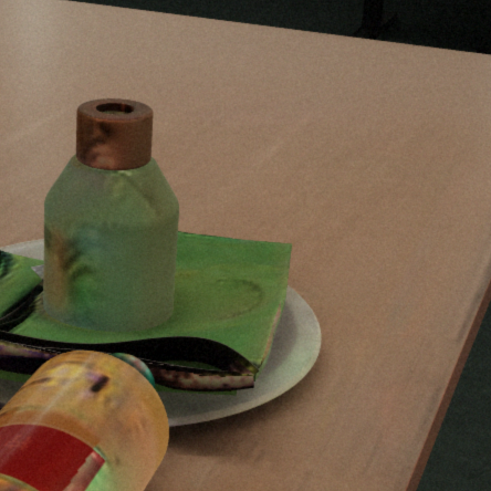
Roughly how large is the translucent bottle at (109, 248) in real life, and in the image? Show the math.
True size ~ 7.6 cm
Opposite edges: (106, 331), (113, 170)
Size in the image = sqrt((113 - 106)**2 + (331 - 170)**2) = 161 px
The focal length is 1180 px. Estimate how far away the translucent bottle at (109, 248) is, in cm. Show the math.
Distance from the camera = focal length * true size / size in the image = 1180 * 7.6 / 161 = 55.7 cm
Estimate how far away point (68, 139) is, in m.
0.884
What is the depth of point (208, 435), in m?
0.517
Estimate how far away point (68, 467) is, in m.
0.391
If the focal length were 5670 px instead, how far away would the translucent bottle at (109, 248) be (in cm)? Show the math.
Distance from the camera = focal length * true size / size in the image = 5670 * 7.6 / 161 = 267.7 cm
